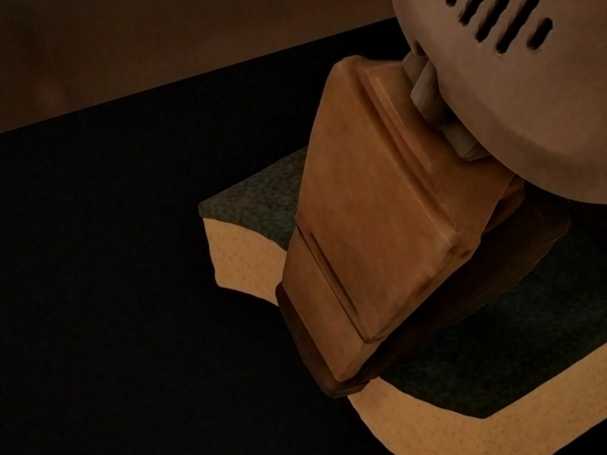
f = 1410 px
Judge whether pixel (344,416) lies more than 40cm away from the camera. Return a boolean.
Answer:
True
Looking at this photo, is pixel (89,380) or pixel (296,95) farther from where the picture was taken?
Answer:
Pixel (296,95).
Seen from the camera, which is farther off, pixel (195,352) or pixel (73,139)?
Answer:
Pixel (73,139).
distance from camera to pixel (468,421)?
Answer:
Approx. 30.3cm.
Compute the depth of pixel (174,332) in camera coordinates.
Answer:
Approx. 59.8cm.
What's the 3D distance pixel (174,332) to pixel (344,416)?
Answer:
Approx. 8.7cm.
